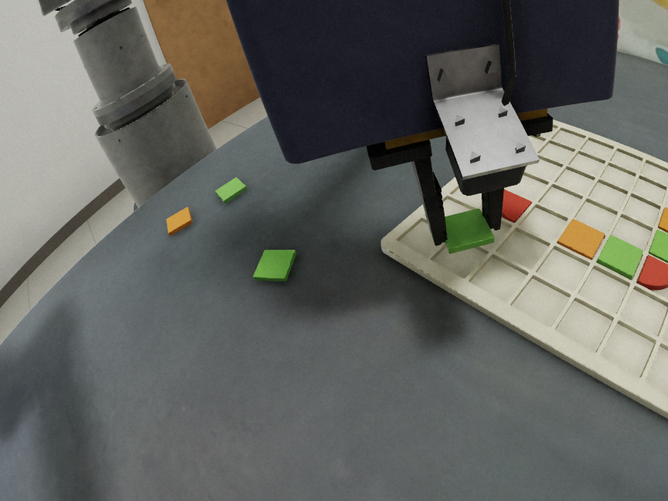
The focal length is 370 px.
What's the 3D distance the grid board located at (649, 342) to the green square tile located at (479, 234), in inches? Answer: 4.7
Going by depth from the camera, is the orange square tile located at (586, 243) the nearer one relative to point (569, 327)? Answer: no
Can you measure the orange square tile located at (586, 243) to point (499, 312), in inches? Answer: 3.2
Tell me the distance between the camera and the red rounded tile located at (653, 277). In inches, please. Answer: 6.3
